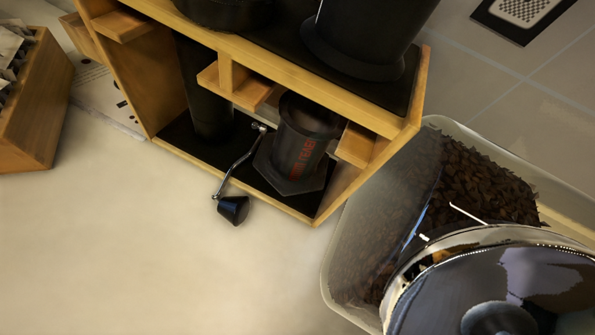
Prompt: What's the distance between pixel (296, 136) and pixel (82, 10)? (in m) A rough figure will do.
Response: 0.19 m

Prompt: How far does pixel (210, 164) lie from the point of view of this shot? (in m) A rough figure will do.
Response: 0.29 m

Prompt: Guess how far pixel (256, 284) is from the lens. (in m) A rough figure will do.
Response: 0.24 m

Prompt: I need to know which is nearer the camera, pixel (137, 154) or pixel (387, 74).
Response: Pixel (387, 74)

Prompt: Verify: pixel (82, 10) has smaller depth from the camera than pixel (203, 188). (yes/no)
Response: Yes

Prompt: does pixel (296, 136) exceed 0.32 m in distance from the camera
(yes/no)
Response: No

